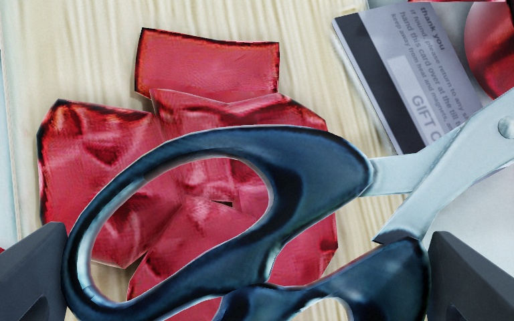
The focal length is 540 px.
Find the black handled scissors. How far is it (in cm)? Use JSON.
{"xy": [294, 166], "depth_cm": 11.1}
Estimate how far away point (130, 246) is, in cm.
19.1
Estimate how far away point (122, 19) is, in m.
0.23
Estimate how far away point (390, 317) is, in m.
0.11
